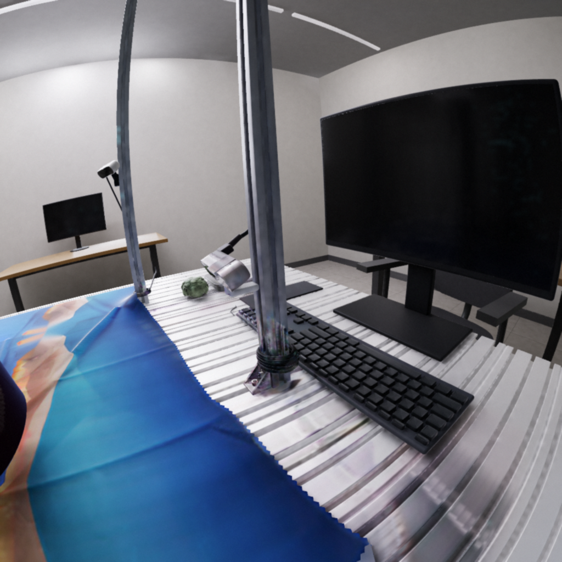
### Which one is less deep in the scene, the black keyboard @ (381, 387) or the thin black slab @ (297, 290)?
The black keyboard.

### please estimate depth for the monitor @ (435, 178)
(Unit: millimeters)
~413 mm.

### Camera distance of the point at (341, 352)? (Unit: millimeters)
~402 mm.

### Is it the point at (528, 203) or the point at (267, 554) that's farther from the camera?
The point at (528, 203).

